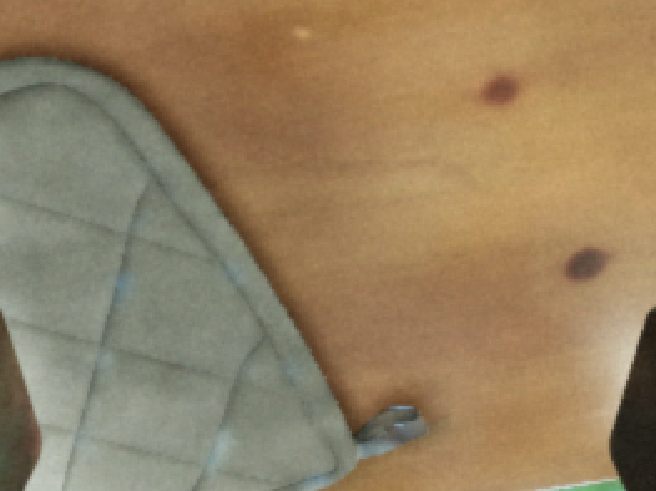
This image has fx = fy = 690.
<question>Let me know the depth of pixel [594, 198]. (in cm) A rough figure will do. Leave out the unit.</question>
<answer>24</answer>
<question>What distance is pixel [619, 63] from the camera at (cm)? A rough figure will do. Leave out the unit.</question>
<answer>22</answer>
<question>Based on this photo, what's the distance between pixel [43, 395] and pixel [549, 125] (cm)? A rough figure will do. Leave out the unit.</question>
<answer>22</answer>
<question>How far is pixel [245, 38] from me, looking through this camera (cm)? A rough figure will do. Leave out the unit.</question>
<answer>21</answer>
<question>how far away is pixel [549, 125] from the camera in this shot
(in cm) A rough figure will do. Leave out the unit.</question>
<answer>23</answer>
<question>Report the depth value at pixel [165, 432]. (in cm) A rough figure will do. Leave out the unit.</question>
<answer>29</answer>
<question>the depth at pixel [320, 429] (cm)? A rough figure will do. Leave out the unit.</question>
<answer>29</answer>
